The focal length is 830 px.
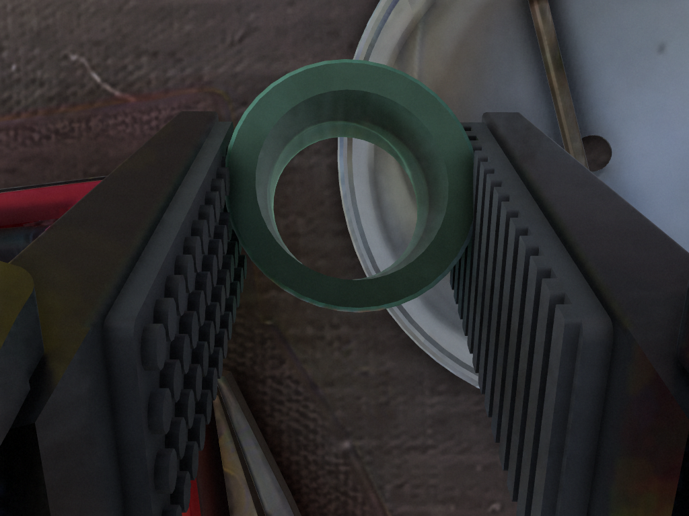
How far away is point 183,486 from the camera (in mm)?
65

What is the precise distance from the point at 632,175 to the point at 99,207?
12.1cm

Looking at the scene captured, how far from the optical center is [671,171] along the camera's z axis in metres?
0.161

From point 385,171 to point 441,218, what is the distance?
7.7 cm

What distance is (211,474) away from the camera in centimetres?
17.7

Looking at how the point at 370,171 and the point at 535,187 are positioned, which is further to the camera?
the point at 370,171

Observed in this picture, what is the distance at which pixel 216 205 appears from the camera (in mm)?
81

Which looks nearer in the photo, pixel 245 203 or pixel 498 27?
pixel 245 203

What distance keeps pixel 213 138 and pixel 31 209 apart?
85 millimetres

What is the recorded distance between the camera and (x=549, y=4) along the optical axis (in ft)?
0.528

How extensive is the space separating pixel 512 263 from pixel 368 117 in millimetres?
41

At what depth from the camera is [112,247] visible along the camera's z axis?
0.062 m

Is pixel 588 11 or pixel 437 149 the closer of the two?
pixel 437 149

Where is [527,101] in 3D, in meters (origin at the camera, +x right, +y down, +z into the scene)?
(0.036, -0.031, 0.164)

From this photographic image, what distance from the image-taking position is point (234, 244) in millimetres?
96

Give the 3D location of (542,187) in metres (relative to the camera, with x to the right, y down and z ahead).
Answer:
(0.018, -0.006, 0.075)

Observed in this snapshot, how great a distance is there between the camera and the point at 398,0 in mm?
145
